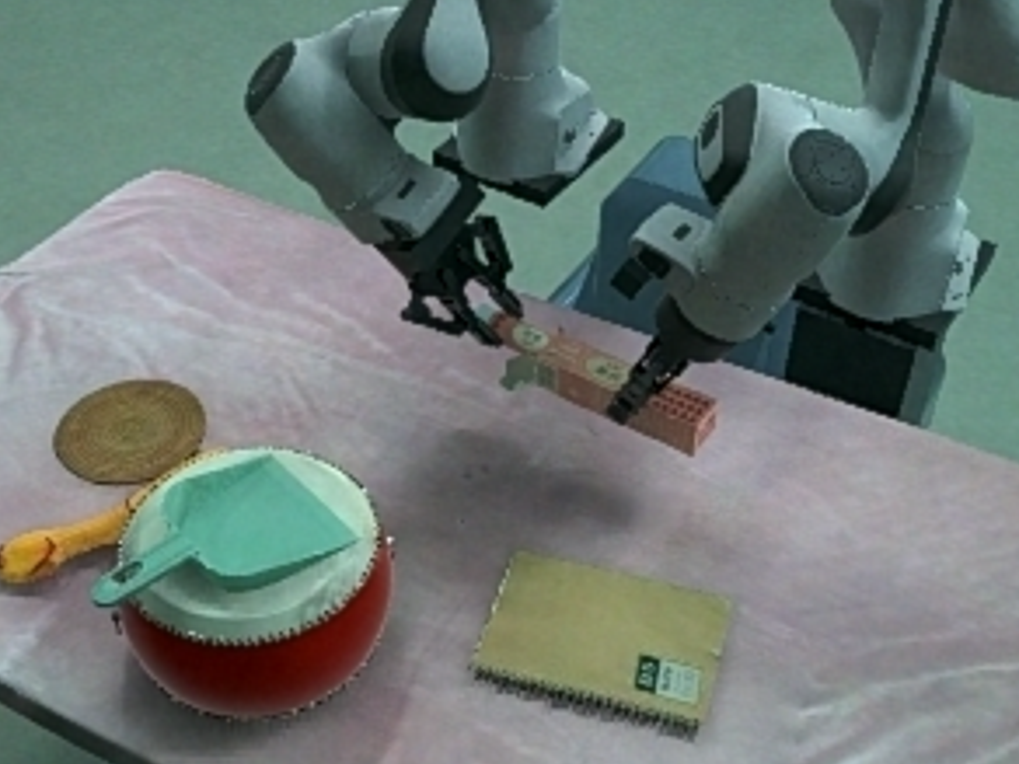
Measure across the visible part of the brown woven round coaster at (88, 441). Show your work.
Physical span ~ 15.3 cm
Edges: (55, 432), (205, 432)
Span in pixels = 205 - 55 = 150 px
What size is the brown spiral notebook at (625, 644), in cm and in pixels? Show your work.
Physical span ~ 19.6 cm
Edges: (492, 611), (715, 667)
Span in pixels = sqrt((715 - 492)**2 + (667 - 611)**2) = 230 px
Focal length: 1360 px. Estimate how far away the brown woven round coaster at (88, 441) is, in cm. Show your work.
Distance = focal length * physical span / span in pixels = 1360 * 15.3 / 150 = 138.7 cm
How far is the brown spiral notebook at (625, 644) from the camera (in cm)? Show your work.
Distance = focal length * physical span / span in pixels = 1360 * 19.6 / 230 = 115.9 cm
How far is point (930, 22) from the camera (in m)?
1.082
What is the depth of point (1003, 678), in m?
1.157
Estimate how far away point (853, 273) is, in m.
1.499
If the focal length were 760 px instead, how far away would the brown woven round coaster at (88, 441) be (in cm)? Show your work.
Distance = focal length * physical span / span in pixels = 760 * 15.3 / 150 = 77.5 cm
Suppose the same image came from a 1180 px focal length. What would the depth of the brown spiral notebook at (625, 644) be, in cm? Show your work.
Distance = focal length * physical span / span in pixels = 1180 * 19.6 / 230 = 100.6 cm
